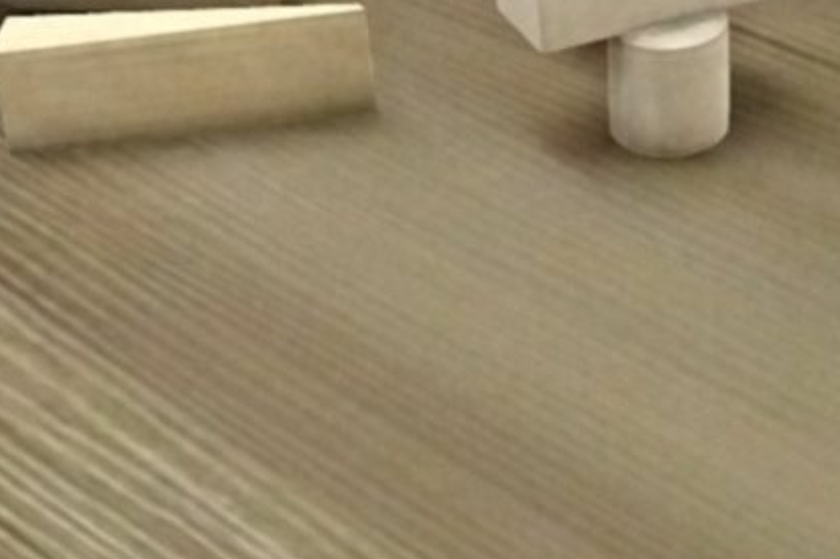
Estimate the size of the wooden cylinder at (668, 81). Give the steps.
Physical size ~ 3.2 cm
Endpoints: (668, 22), (668, 156)
Size in the image = 156 - 22 = 134 px
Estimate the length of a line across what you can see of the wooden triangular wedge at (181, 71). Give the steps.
Physical size ~ 3.1 cm
Endpoints: (174, 10), (189, 133)
Size in the image = sqrt((189 - 174)**2 + (133 - 10)**2) = 124 px
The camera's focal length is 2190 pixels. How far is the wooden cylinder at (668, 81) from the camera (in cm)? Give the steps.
Depth = focal length * physical size / size in the image = 2190 * 3.2 / 134 = 52.3 cm
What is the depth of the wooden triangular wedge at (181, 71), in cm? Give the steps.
Depth = focal length * physical size / size in the image = 2190 * 3.1 / 124 = 54.8 cm
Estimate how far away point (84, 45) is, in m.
0.527
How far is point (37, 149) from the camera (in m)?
0.540
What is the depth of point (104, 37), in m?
0.528
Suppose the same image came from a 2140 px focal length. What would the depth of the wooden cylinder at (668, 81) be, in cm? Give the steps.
Depth = focal length * physical size / size in the image = 2140 * 3.2 / 134 = 51.1 cm
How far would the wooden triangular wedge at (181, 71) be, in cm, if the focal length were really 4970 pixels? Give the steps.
Depth = focal length * physical size / size in the image = 4970 * 3.1 / 124 = 124.2 cm
